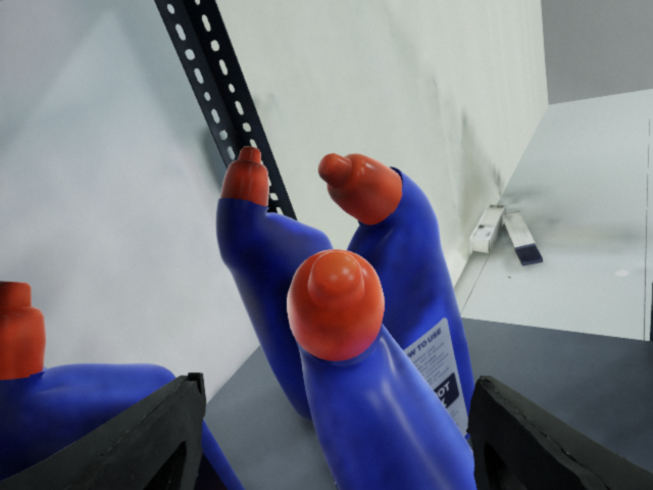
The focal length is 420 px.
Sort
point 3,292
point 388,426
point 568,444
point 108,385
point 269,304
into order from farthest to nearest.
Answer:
point 269,304 → point 108,385 → point 3,292 → point 388,426 → point 568,444

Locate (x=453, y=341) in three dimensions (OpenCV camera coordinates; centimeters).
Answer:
(7.7, 5.8, 25.5)

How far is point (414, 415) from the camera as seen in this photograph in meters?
0.133

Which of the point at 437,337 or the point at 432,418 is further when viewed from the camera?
the point at 437,337

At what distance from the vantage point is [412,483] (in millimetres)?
125

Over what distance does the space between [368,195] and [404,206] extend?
0.076 ft

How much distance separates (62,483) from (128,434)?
0.044ft

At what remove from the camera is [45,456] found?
18.0 centimetres

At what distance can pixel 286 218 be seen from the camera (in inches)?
11.93

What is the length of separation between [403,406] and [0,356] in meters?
0.162

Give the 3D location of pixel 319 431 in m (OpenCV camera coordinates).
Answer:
(-0.002, 0.066, 0.150)

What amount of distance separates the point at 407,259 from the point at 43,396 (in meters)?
0.180

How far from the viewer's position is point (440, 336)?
0.244 meters

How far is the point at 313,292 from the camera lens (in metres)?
0.114

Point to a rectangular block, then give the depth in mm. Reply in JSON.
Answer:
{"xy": [531, 258], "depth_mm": 1866}

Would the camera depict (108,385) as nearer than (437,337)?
Yes

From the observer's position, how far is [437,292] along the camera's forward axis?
0.770 ft

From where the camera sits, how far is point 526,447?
0.216 ft
